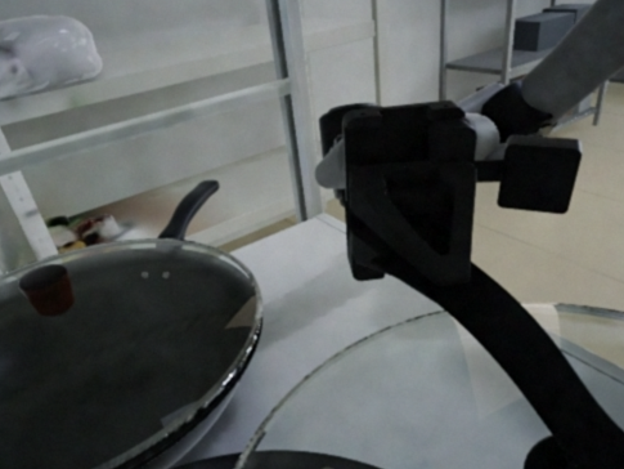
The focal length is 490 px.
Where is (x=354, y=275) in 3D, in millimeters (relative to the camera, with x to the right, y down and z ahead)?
(27, 25, 296)

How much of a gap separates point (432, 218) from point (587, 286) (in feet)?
5.75

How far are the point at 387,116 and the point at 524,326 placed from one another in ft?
0.44

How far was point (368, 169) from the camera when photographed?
266 millimetres

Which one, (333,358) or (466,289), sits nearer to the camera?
(466,289)

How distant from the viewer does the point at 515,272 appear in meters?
1.88

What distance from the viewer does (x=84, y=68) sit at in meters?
1.32

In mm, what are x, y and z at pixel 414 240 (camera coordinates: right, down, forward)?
(49, 3, 230)

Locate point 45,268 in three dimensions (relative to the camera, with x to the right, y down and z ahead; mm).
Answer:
(-214, 29, 404)

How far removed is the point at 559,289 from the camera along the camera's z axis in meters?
1.76

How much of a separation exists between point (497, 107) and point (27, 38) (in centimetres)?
113.7

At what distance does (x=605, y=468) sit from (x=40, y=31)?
1.43 m

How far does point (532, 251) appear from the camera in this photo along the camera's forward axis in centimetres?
199.4

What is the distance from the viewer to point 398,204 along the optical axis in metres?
0.26

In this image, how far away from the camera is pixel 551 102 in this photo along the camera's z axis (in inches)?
22.62

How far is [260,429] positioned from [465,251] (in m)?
0.14

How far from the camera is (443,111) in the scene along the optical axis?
0.27 m

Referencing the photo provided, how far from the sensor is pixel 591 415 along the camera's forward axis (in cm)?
17.7

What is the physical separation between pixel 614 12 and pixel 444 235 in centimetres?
40.5
